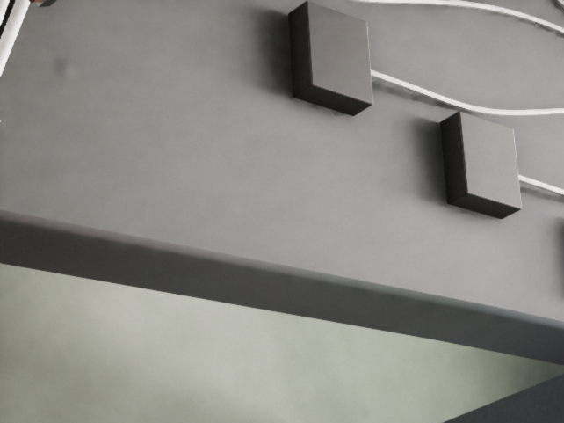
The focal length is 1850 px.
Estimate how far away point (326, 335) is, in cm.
160.4
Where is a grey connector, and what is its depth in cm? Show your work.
Location: (465, 156)
Edges: (476, 117), (485, 214)
Span in the image = sqrt((485 - 476)^2 + (214 - 117)^2) = 97 px
Real span: about 3.2 cm
Distance from the camera = focal length * real span / span in the image = 1850 * 3.2 / 97 = 61.0 cm
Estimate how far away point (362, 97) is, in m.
0.567
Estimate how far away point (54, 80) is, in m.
0.506
